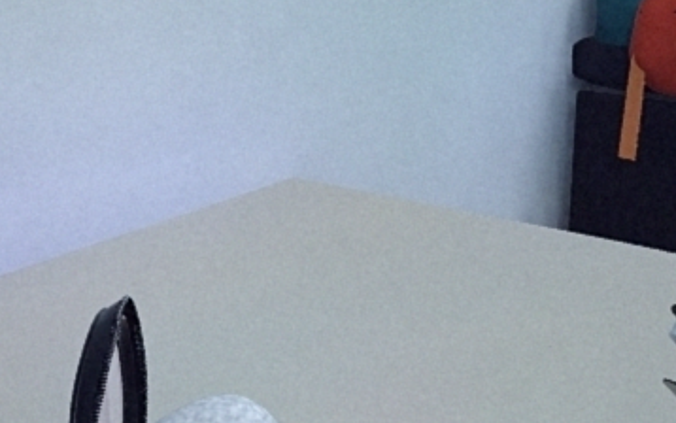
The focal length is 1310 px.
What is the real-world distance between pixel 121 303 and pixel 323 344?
466 millimetres

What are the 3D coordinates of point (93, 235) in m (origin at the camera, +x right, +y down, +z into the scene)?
(-0.227, 0.022, 1.210)

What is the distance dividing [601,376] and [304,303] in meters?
0.245

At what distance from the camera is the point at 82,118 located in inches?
46.25

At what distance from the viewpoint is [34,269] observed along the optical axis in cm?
110.0

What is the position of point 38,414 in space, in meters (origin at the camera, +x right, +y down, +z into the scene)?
(-0.192, 0.130, 0.827)

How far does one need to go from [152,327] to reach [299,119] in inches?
20.19

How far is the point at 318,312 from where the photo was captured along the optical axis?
39.40 inches

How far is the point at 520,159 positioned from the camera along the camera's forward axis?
1874 mm

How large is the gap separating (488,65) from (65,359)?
973mm

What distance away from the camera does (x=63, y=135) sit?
1159 mm

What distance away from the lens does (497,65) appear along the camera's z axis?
69.89 inches

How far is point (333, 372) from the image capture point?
2.925 feet

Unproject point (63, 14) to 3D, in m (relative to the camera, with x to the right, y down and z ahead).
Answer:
(-0.239, -0.172, 1.137)

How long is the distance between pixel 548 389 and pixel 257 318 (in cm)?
23.7

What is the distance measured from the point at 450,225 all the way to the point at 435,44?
0.481m

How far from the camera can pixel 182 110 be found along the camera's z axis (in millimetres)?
1282

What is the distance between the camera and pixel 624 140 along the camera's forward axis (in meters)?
1.875
